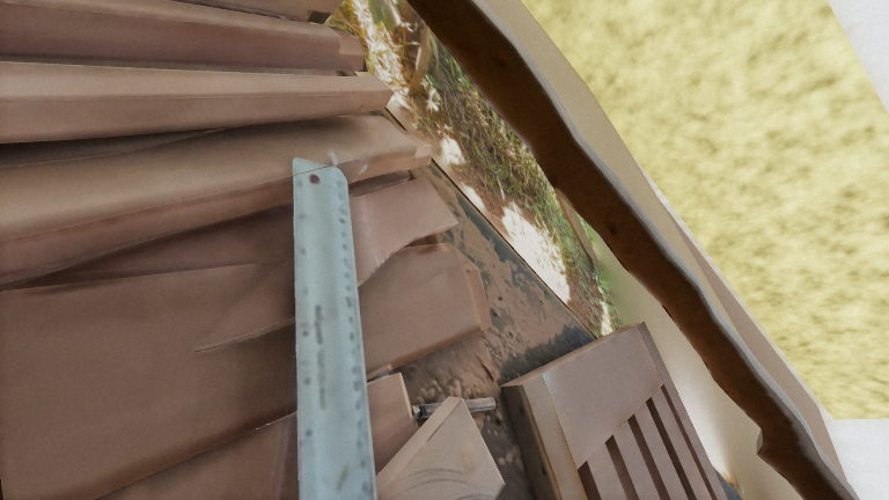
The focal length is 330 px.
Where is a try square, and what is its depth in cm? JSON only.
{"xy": [332, 266], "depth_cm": 20.7}
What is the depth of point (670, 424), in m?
0.475
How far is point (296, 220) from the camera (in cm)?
20.4
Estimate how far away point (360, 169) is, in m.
0.272
